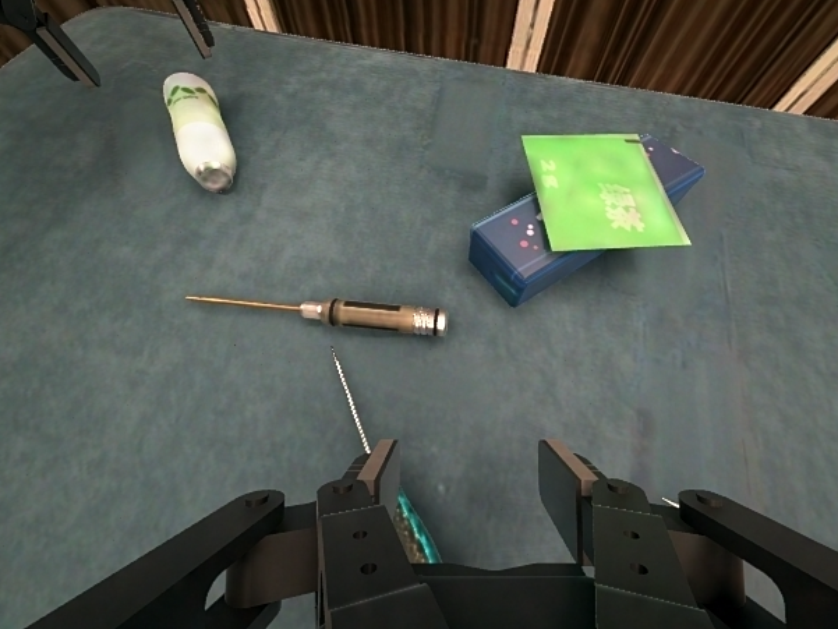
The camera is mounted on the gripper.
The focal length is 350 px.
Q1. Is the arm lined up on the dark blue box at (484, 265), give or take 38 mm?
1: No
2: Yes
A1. 1

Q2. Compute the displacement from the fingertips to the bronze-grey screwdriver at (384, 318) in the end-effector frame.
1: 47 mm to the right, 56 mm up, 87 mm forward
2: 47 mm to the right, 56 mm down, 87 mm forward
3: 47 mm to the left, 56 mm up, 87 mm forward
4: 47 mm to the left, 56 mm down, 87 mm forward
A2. 3

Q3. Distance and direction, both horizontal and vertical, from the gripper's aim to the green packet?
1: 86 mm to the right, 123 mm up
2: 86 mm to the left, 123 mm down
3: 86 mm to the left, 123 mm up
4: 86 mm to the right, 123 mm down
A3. 1

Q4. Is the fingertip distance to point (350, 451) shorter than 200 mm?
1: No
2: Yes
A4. 2

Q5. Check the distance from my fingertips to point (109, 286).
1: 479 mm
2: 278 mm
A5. 2

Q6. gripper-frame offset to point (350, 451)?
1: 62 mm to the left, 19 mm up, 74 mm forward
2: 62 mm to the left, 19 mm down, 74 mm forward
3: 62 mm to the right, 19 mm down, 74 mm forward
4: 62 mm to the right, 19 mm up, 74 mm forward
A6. 2

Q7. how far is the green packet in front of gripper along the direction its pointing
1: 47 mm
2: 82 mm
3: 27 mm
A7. 2

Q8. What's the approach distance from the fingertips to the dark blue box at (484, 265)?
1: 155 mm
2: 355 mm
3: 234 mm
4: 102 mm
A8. 4

